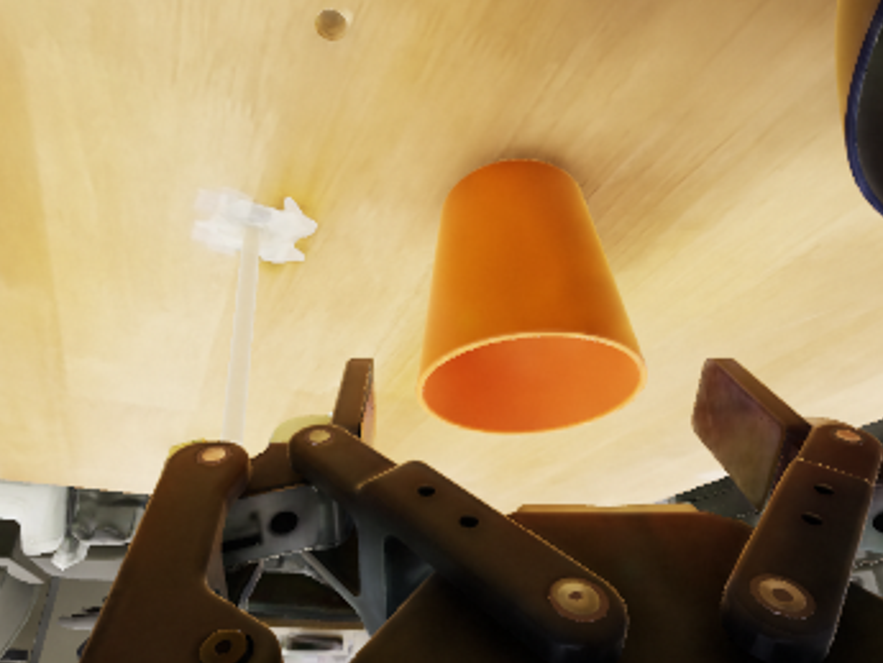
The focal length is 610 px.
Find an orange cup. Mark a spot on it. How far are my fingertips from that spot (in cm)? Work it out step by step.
Where the fingertips would meet: pixel (530, 368), depth ≈ 17.2 cm
Orange cup: pixel (502, 270), depth ≈ 19.0 cm
Ahead = object depth − fingertip depth = 19.0 − 17.2 = 1.8 cm
Right of the fingertips ≈ -0.5 cm
Down from the fingertips ≈ -3.1 cm
Distance = √(ahead² + right² + down²) = √(1.8² + (-0.5)² + (-3.1)²) = 3.6 cm
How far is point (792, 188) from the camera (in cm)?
24.0
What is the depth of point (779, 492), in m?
0.093
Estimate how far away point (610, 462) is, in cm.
51.4
